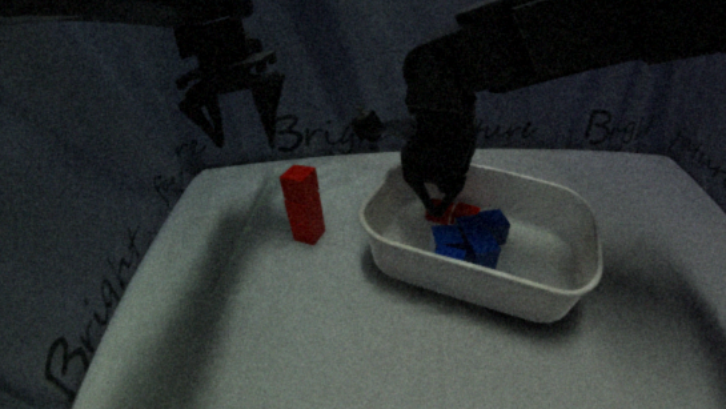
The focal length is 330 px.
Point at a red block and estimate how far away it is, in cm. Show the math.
Position in the image: (300, 176)
Endpoints: (281, 184), (318, 184)
Size in the image = 318 - 281 = 37 px
Physical size: about 4.3 cm
Depth = focal length * physical size / size in the image = 330 * 4.3 / 37 = 38.4 cm
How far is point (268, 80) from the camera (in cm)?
30.7
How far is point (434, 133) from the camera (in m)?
0.304
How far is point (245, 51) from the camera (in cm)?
31.3
